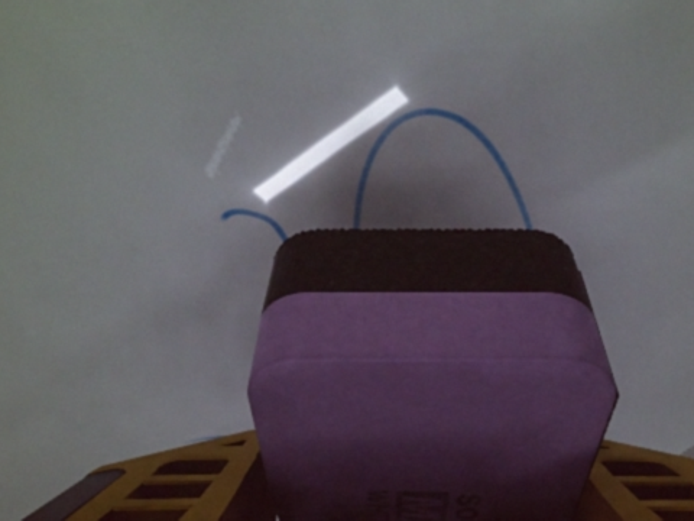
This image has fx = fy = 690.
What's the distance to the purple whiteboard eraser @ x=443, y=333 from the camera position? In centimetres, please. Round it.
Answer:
9 cm
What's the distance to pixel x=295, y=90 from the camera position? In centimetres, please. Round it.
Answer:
14 cm
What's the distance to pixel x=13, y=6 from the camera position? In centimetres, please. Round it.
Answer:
13 cm
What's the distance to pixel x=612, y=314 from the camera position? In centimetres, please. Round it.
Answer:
18 cm
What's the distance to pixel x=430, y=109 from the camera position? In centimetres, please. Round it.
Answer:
14 cm
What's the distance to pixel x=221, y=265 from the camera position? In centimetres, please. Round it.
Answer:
18 cm
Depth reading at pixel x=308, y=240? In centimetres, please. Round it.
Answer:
11 cm
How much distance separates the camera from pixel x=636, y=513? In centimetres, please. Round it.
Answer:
9 cm
